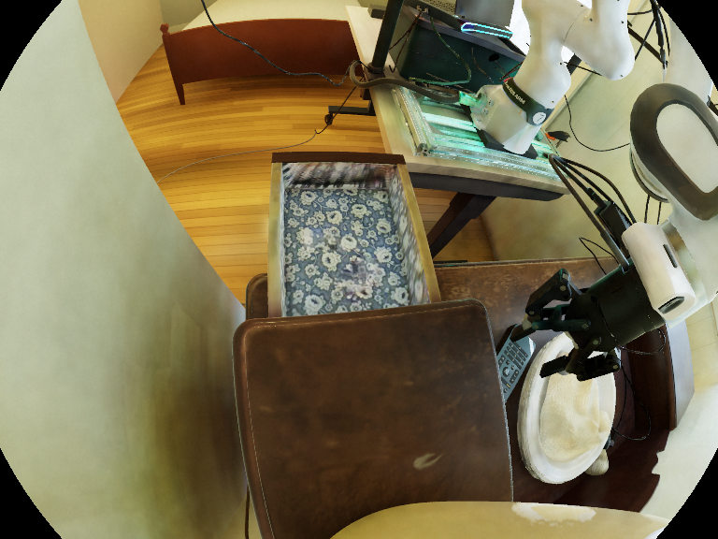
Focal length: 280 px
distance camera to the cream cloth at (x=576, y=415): 282mm
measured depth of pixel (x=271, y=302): 251mm
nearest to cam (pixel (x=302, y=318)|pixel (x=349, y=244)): Pixel (x=302, y=318)
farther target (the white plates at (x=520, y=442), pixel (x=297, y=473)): The white plates at (x=520, y=442)
